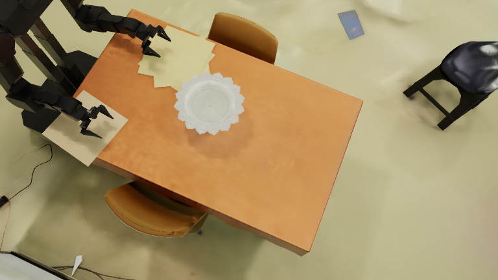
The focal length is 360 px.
Input: For the pedestal dish, is its width over 15 cm?
Output: Yep
Input: How far from the camera would you say the pedestal dish is? No need to be exact.
Output: 162 cm
